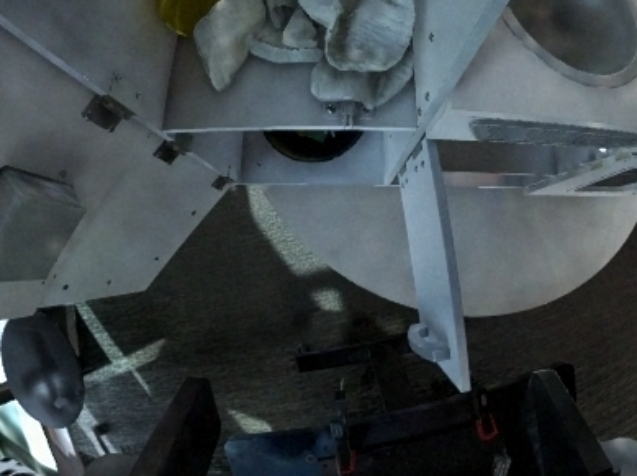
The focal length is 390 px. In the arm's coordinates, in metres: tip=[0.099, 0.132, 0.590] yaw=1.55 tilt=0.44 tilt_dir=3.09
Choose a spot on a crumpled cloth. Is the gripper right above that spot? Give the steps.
Crumpled cloth: pixel (284, 2)
Spot straight below the gripper: (348, 272)
Offset right in the image ≈ -0.061 m
Offset up in the image ≈ 0.254 m
Image right, in the arm's axes = (cos(yaw), sin(yaw)) = (cos(1.55), sin(1.55)) = (0.021, 1.000)
Image up, in the arm's axes = (-sin(yaw), cos(yaw)) = (-1.000, 0.021)
Move = offset right × image right + offset up × image up = -0.061 × (0.021, 1.000) + 0.254 × (-1.000, 0.021) = (-0.255, -0.056) m
Goal = tip + move = (0.099, 0.132) + (-0.255, -0.056) = (-0.156, 0.076) m
Length of the move = √((-0.255)² + (-0.056)²) = 0.261 m
Lined up (within 0.02 m)? 0.261 ≥ 0.02, so no
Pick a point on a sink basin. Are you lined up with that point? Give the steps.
Sink basin: pixel (562, 26)
Spot straight below the gripper: (348, 272)
Offset right in the image ≈ 0.216 m
Offset up in the image ≈ 0.258 m
Image right, in the arm's axes = (cos(yaw), sin(yaw)) = (cos(1.55), sin(1.55)) = (0.021, 1.000)
Image up, in the arm's axes = (-sin(yaw), cos(yaw)) = (-1.000, 0.021)
Move = offset right × image right + offset up × image up = 0.216 × (0.021, 1.000) + 0.258 × (-1.000, 0.021) = (-0.253, 0.221) m
Goal = tip + move = (0.099, 0.132) + (-0.253, 0.221) = (-0.154, 0.353) m
Length of the move = √((-0.253)² + 0.221²) = 0.336 m
Lined up (within 0.02 m)? 0.336 ≥ 0.02, so no
